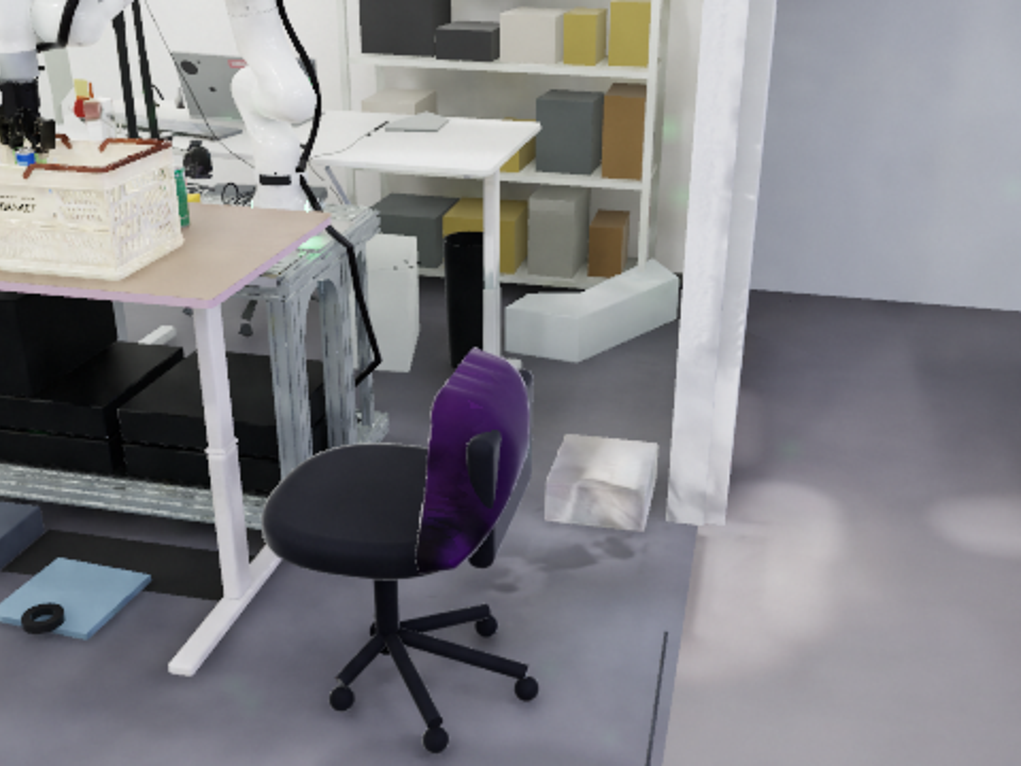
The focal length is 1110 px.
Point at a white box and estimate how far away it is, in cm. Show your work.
Pixel: (620, 481)
Endpoints: (549, 475), (652, 488)
Size in the image = sqrt((652 - 549)^2 + (488 - 475)^2) = 104 px
Physical size ≈ 27.8 cm
Depth = focal length * physical size / size in the image = 1110 * 27.8 / 104 = 296.7 cm
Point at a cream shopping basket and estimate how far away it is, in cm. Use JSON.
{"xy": [7, 188], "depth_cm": 201.3}
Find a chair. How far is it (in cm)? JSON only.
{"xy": [335, 488], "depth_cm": 220.5}
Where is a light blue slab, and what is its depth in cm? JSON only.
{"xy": [81, 598], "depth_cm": 258.8}
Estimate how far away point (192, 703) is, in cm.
230.0
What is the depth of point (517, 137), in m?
3.383
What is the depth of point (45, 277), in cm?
205.0
